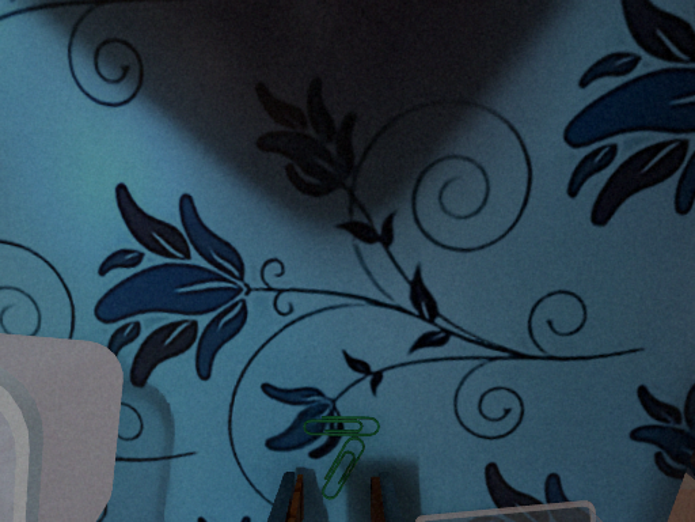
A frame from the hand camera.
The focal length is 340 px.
In camera coordinates, the green paper clip at pixel (x=316, y=420) has a depth of 12.8 centimeters.
The camera sees the point at (x=0, y=396) at a depth of 7.8 centimeters.
The distance between the camera and the point at (x=7, y=374) comes out to 8.1 centimeters.
The real-world distance between the green paper clip at pixel (x=316, y=420) and the point at (x=0, y=396) is approximately 9.0 centimeters.
